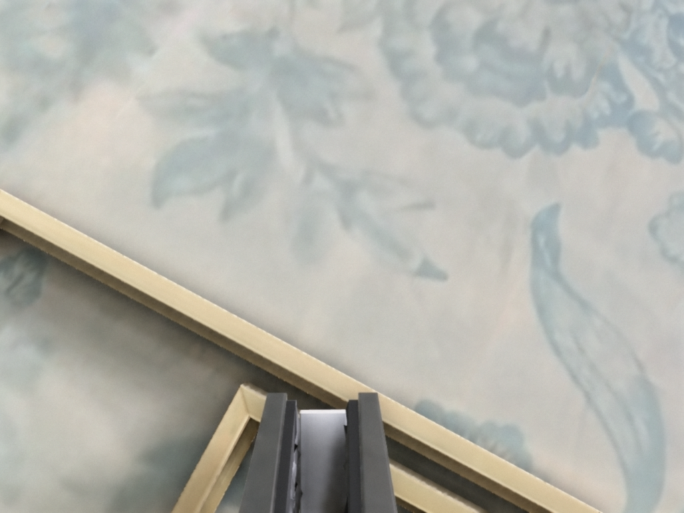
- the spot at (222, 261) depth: 19 cm.
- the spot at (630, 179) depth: 20 cm.
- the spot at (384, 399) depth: 16 cm.
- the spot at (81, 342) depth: 18 cm.
